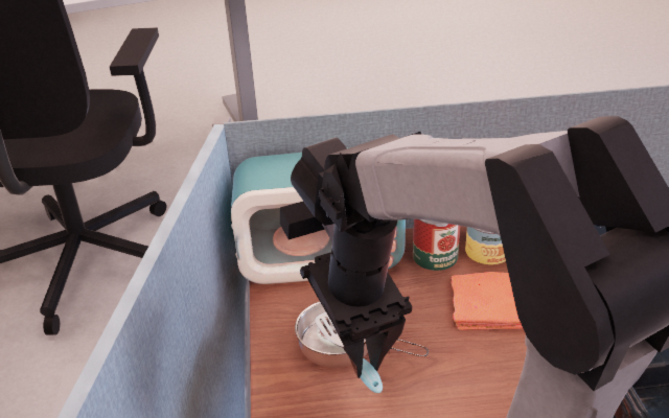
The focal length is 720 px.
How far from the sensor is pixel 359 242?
2.097ft

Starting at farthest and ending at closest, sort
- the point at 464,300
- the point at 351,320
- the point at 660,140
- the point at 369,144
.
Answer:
the point at 660,140 > the point at 464,300 > the point at 351,320 > the point at 369,144

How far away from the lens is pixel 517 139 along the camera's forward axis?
44.9 cm

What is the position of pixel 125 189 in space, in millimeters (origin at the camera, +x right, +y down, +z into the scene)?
(-751, -70, 2596)

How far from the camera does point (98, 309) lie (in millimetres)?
2063

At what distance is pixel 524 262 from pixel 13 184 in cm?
161.1

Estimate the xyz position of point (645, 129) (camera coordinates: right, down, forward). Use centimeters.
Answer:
(45.9, -11.8, 106.4)

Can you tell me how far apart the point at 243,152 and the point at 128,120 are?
3.532ft

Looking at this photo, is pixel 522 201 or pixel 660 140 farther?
pixel 660 140

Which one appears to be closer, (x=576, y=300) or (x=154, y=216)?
(x=576, y=300)

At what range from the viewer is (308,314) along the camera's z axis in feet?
3.03

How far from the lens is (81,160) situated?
5.937ft

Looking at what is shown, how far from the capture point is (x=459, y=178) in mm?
465

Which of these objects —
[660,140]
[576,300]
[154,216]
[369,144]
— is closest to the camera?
[576,300]

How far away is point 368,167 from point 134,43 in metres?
1.48

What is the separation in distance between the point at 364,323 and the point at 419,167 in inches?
9.70

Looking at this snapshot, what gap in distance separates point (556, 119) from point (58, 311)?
1.57 metres

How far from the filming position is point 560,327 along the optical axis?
1.278ft

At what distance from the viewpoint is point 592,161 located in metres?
0.42

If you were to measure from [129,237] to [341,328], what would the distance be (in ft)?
5.86

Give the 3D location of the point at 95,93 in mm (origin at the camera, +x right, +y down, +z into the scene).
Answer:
(-709, -343, 2140)

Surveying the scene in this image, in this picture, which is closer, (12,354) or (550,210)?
(550,210)

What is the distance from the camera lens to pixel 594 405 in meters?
0.43
